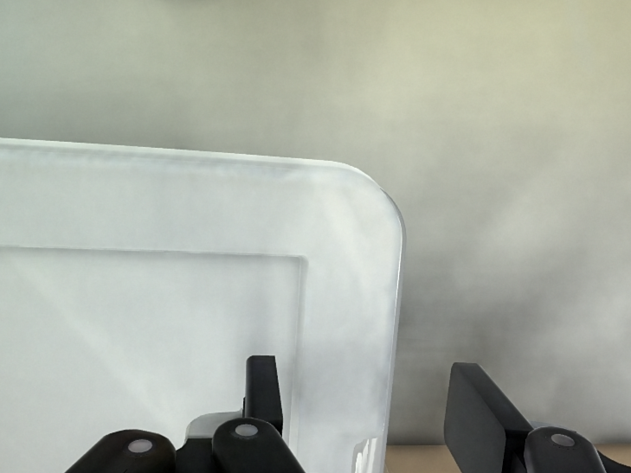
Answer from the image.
Query: Estimate the distance that separates the spot at pixel (84,293) and the white plastic bin near (372,467). I need it in millimeters.
Result: 91
Query: Distance of the white plastic bin near (372,467) from the lens, in millimeters?
Result: 183
Query: Which sits in front relative to the camera, the spot at pixel (453,22) or the spot at pixel (84,293)?
Result: spot at pixel (84,293)
Query: What depth would a depth sensor at the camera report for the spot at pixel (285,92), in millimeters?
Result: 273
Query: Determine whether the spot at pixel (514,17) is located at a distance greater than 200 millimeters from the camera. Return a boolean.
Result: True
Query: Now determine: the spot at pixel (531,127) or the spot at pixel (88,287), which is farther from the camera?
Result: spot at pixel (531,127)
Query: In the actual world, the spot at pixel (453,22) is how far from the spot at pixel (285,92), in millimeters?
Result: 72
